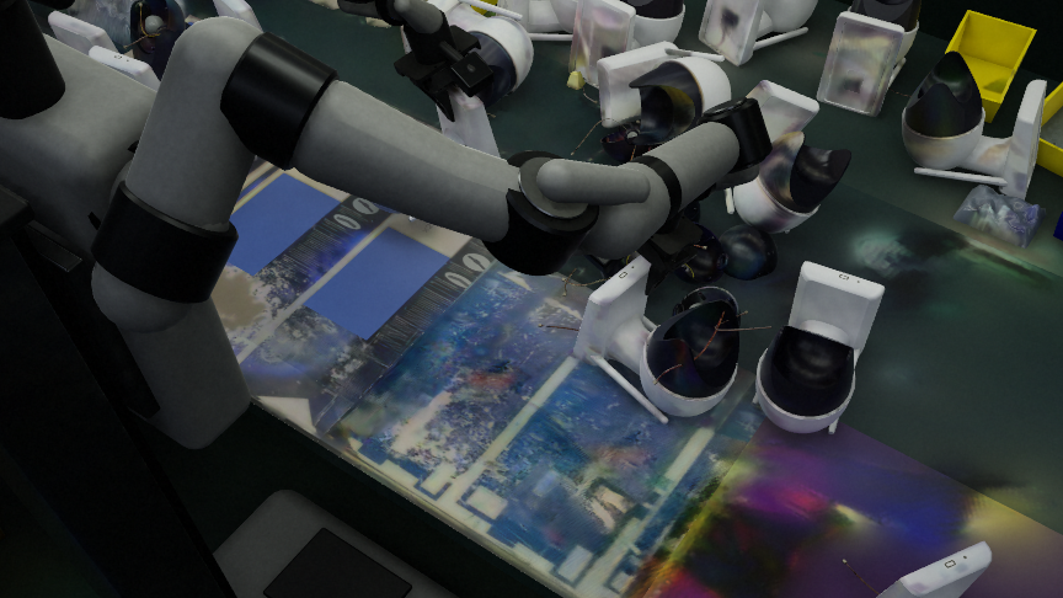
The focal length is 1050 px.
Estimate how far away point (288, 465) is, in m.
2.13
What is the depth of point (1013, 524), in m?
1.22
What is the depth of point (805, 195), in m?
1.40
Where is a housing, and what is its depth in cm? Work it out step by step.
Position in the image: (618, 326)
Edges: (598, 288), (729, 388)
Size in the image = √((729 − 598)² + (388 − 288)²) = 165 px
Physical size ≈ 19.6 cm
Distance from the camera = focal length × physical size ÷ size in the image = 1050 × 19.6 ÷ 165 = 124.7 cm
